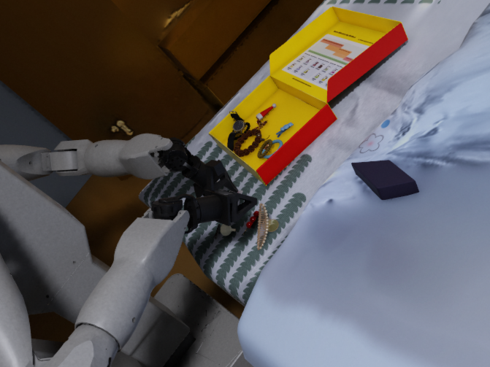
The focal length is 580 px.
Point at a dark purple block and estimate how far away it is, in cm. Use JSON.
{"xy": [383, 182], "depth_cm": 114.1}
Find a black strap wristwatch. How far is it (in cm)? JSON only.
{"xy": [241, 123], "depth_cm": 177.5}
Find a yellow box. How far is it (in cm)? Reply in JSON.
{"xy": [328, 63], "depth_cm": 163.0}
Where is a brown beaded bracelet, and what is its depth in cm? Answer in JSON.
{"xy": [239, 143], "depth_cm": 171.6}
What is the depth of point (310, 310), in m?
1.10
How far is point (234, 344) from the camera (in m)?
1.59
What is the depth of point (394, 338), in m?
0.95
